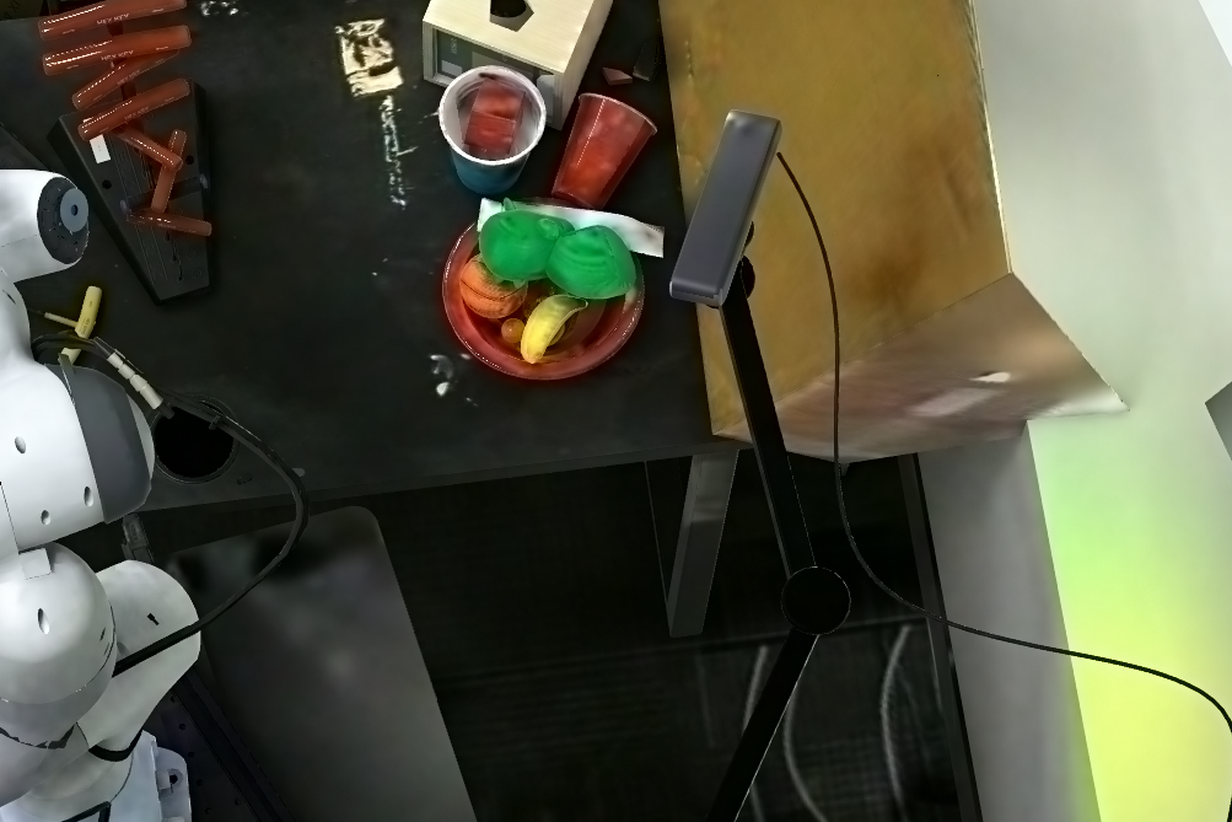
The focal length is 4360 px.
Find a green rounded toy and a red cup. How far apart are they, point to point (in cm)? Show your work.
Green rounded toy: pixel (518, 231), depth ≈ 392.0 cm
Red cup: pixel (588, 165), depth ≈ 403.0 cm
Gap in the image plane ≈ 8.7 cm
Depth gap = 403.0 - 392.0 = 11.0 cm
Straight-line distance = √(gap in the image plane² + depth gap²) = √(8.7² + 11.0²) = 14.0 cm
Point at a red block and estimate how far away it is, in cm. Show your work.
Location: (496, 134)
Opposite edges: (484, 148), (508, 84)
Size in the image = √((508 - 484)² + (148 - 84)²) = 68 px
True size ≈ 6.2 cm
Depth = focal length × true size / size in the image = 4360 × 6.2 / 68 = 397.5 cm
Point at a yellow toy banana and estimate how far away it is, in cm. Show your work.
Location: (532, 340)
Opposite edges: (521, 352), (570, 296)
Size in the image = √((570 - 521)² + (352 - 296)²) = 74 px
True size ≈ 6.8 cm
Depth = focal length × true size / size in the image = 4360 × 6.8 / 74 = 400.6 cm
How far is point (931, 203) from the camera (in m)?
3.79
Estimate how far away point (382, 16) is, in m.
4.13
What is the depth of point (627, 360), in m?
4.04
